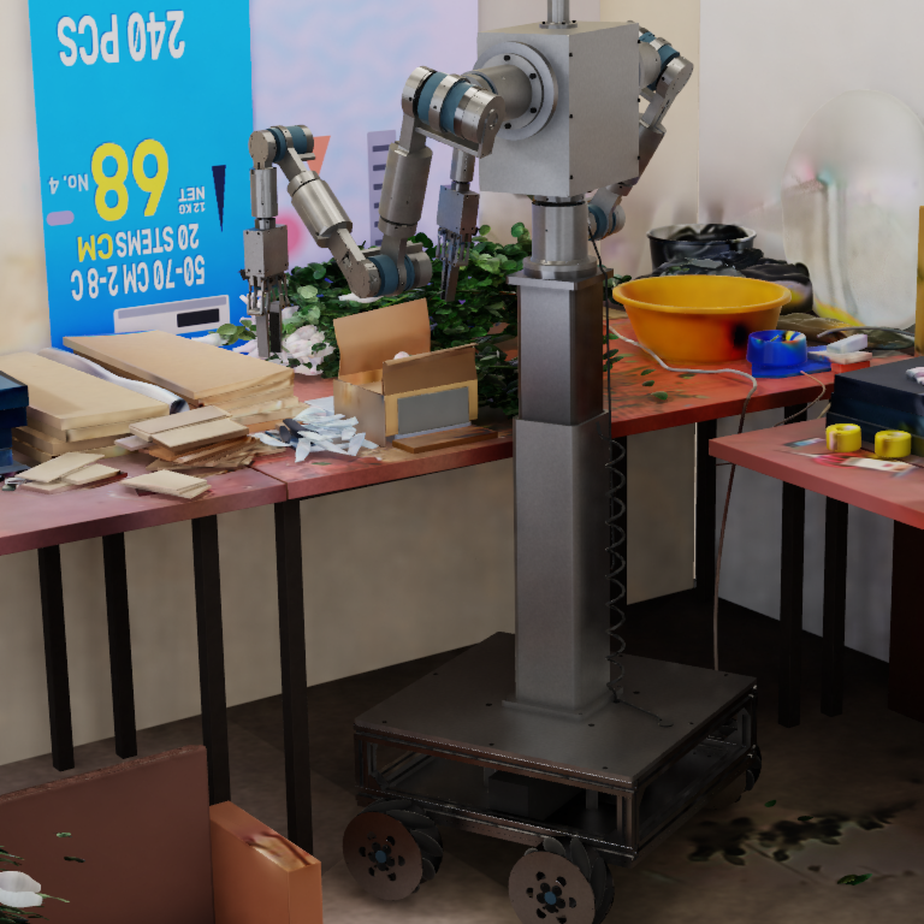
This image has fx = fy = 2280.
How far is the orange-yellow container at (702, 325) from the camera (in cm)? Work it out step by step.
Real size ≈ 32.1 cm
Edges: (629, 318), (778, 318)
Size in pixels = 778 − 629 = 149 px
Depth = focal length × real size / size in pixels = 2280 × 32.1 / 149 = 491.2 cm
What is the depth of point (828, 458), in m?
4.122
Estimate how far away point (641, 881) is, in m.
4.325
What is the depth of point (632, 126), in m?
4.106
